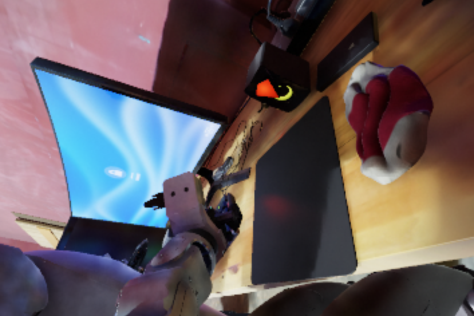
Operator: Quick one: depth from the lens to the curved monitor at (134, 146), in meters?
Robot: 0.573 m
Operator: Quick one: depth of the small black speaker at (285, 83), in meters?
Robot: 0.388 m
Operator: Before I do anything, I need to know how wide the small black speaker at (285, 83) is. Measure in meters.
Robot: 0.118 m
